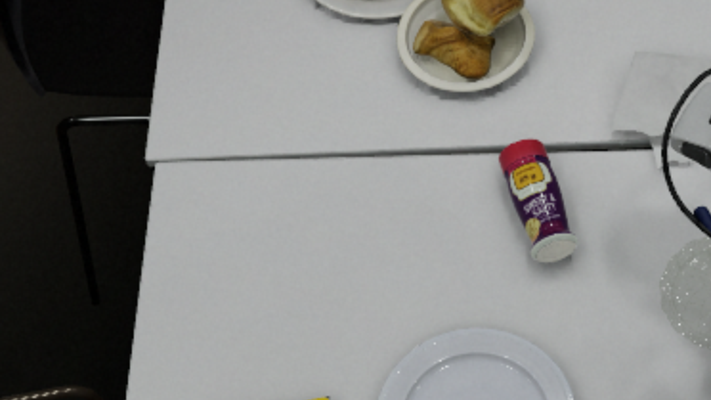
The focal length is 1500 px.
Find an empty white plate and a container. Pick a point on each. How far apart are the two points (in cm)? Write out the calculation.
Empty white plate: at (461, 393), depth ≈ 143.2 cm
Container: at (538, 207), depth ≈ 147.6 cm
Offset across the image ≈ 19.3 cm
Depth offset = 147.6 - 143.2 = 4.4 cm
Distance = √(offset across the image² + depth offset²) = √(19.3² + 4.4²) = 19.8 cm
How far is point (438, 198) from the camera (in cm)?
154.1
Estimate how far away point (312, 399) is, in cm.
143.7
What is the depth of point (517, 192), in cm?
149.3
